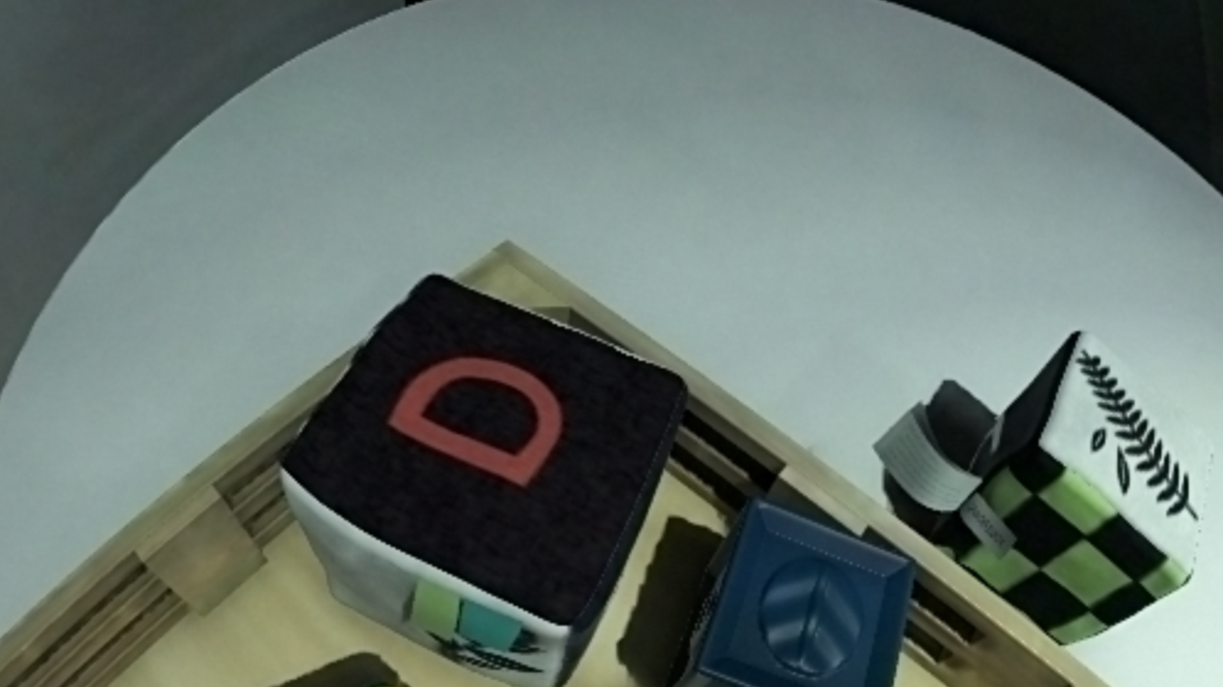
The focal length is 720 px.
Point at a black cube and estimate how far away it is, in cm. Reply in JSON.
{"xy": [428, 464], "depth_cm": 16.2}
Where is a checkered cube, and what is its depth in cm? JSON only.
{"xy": [1108, 543], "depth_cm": 19.0}
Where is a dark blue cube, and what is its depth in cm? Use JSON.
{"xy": [777, 626], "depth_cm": 17.8}
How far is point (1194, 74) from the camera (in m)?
0.578
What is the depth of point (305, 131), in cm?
36.8
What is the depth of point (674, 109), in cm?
41.1
